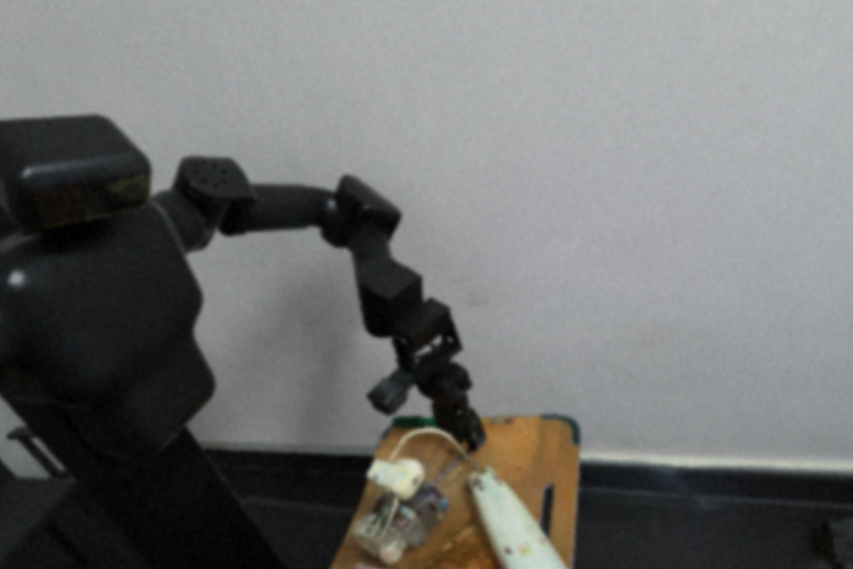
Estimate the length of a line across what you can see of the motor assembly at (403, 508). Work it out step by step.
Physical size ≈ 15.3 cm
Endpoints: (389, 564), (416, 462)
Size in the image = √((416 − 389)² + (564 − 462)²) = 106 px
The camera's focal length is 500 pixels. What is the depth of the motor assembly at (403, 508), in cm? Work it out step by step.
Depth = focal length × physical size / size in the image = 500 × 15.3 / 106 = 72.2 cm
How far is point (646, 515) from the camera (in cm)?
122.6
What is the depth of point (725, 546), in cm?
110.1
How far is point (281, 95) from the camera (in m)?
1.08
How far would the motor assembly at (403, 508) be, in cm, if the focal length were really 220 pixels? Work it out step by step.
Depth = focal length × physical size / size in the image = 220 × 15.3 / 106 = 31.8 cm
